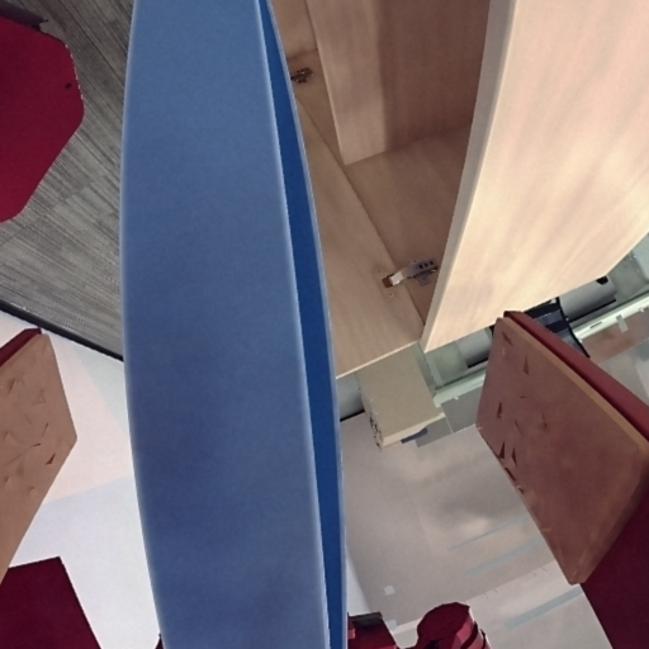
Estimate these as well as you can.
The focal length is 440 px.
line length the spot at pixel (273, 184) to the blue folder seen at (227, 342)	3 centimetres
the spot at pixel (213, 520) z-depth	8 centimetres
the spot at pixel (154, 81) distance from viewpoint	9 centimetres
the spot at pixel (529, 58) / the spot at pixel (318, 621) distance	25 centimetres
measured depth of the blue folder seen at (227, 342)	8 centimetres
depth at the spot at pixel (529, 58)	18 centimetres
